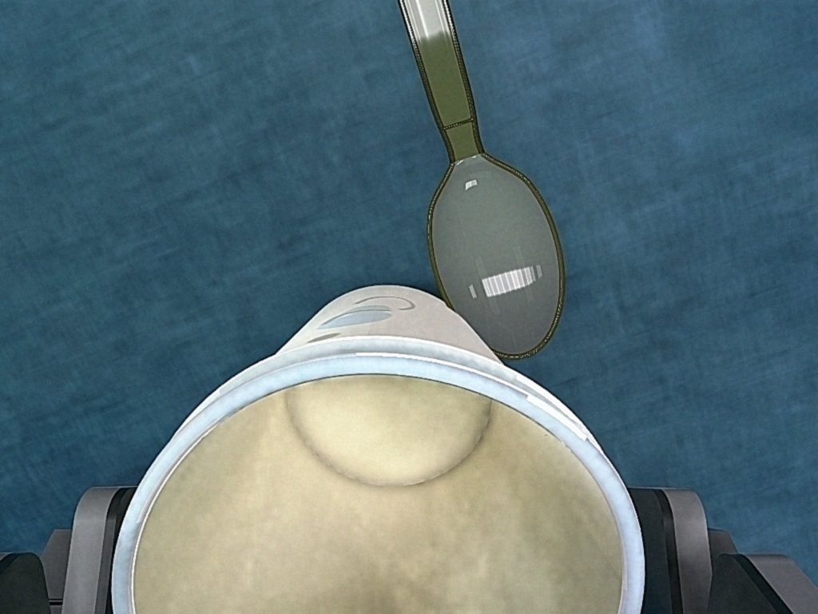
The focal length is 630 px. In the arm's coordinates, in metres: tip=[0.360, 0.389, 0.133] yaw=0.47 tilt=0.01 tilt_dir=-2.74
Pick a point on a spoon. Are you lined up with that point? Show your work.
Spoon: pixel (522, 298)
Spot straight below the gripper: (395, 384)
Offset right in the image ~ 0.031 m
Offset up in the image ~ 0.020 m
Image right, in the arm's axes = (cos(yaw), sin(yaw)) = (cos(0.47), sin(0.47)) = (0.892, 0.453)
Image up, in the arm's axes = (-sin(yaw), cos(yaw)) = (-0.453, 0.892)
Move = offset right * image right + offset up * image up = 0.031 * (0.892, 0.453) + 0.020 * (-0.453, 0.892) = (0.019, 0.032) m
Goal = tip + move = (0.360, 0.389) + (0.019, 0.032) = (0.379, 0.421) m
Distance to move = sqrt(0.019**2 + 0.032**2) = 0.037 m
Lined up (within 0.02 m)? 0.037 >= 0.02, so no
